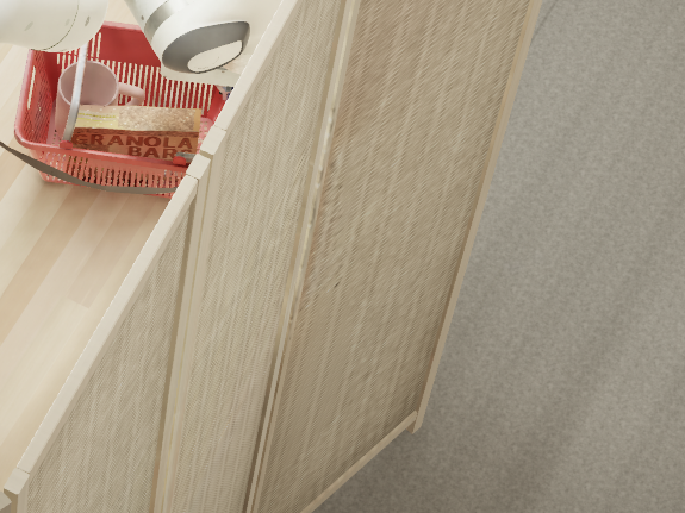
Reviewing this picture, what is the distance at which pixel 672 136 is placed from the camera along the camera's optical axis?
213.08 inches

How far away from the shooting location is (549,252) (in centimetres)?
527.8

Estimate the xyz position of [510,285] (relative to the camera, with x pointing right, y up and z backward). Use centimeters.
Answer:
(25.9, -4.4, -524.1)

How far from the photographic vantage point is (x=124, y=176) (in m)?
4.337

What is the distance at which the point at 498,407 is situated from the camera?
513.1 centimetres

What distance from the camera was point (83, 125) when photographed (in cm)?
423.4

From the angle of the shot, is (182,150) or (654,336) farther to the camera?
(654,336)

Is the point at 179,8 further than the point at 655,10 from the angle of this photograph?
No

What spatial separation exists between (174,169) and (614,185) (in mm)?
1308

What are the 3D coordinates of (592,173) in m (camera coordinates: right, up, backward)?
(0.394, 0.131, -5.361)

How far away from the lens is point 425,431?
5.097 m

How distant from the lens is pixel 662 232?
5.320 metres

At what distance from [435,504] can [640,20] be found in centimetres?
95.4

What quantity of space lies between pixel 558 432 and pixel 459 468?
0.545 feet

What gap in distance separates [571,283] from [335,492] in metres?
0.526

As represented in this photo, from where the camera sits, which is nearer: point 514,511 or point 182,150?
point 182,150

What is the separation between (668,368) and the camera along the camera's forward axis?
17.054 ft

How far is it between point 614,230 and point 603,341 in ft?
0.657

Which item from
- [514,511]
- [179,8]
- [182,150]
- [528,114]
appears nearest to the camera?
[179,8]

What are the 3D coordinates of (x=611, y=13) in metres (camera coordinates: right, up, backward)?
(0.436, 0.394, -5.519)

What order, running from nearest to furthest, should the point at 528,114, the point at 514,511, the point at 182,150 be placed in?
the point at 182,150
the point at 514,511
the point at 528,114

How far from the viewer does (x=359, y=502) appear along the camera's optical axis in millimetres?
5024

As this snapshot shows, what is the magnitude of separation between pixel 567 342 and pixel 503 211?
0.246 m
